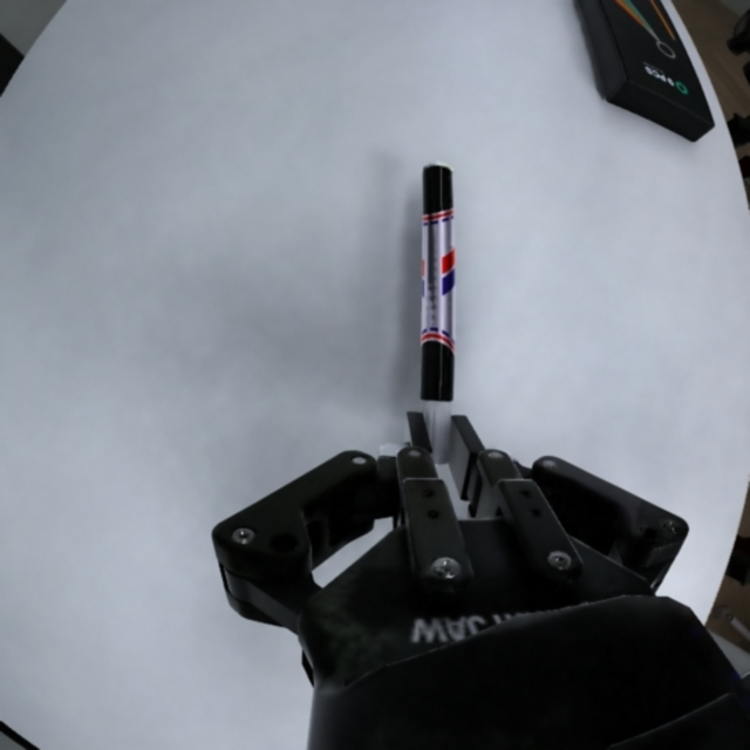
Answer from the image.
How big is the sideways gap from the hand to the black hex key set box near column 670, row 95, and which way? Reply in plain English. To be in line with the black hex key set box near column 670, row 95, the fingertips should slide 198 millimetres right.
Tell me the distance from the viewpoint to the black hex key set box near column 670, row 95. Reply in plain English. The camera depth at the black hex key set box near column 670, row 95 is 177 millimetres.
